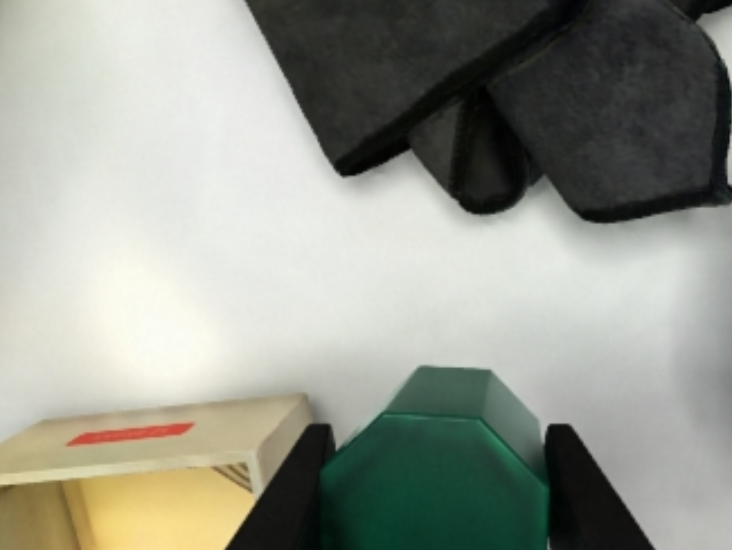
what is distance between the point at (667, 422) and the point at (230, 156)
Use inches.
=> Around 8.4 inches
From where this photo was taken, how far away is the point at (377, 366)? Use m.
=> Around 0.282 meters
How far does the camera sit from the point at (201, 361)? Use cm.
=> Around 29.9 centimeters
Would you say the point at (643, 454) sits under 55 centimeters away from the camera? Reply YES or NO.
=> YES
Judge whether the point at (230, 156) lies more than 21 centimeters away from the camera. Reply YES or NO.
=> YES
